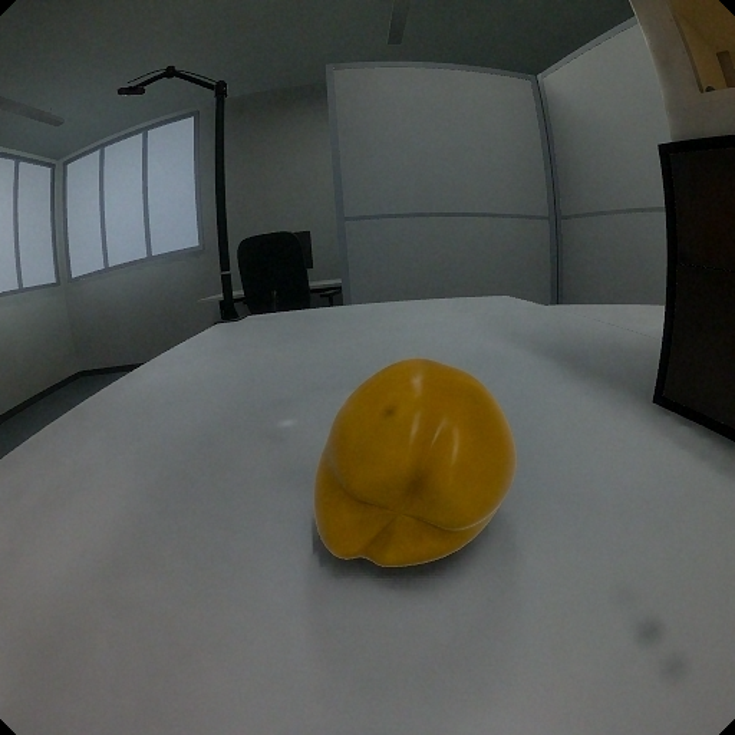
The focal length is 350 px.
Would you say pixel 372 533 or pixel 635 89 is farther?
pixel 635 89

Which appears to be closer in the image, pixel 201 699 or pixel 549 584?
pixel 201 699

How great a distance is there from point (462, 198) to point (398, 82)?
23.59 inches

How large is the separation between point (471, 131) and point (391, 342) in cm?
129.1

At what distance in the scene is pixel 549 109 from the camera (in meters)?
1.139

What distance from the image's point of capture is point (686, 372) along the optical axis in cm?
18.6

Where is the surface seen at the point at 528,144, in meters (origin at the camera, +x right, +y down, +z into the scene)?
(0.724, -1.001, 1.233)

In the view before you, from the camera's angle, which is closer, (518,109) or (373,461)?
(373,461)

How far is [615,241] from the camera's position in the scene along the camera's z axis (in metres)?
1.023

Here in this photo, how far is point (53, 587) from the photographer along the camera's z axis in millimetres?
90

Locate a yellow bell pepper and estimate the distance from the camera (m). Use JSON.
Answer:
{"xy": [384, 481], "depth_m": 0.101}

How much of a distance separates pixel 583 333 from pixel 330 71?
1459 mm

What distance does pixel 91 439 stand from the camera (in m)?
0.235

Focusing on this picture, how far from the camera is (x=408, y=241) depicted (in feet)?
4.463

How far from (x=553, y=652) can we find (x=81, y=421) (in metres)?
0.409

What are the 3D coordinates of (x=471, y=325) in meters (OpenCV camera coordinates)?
(0.173, -0.070, 0.562)

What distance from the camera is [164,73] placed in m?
0.644

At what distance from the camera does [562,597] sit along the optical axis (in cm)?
9.3
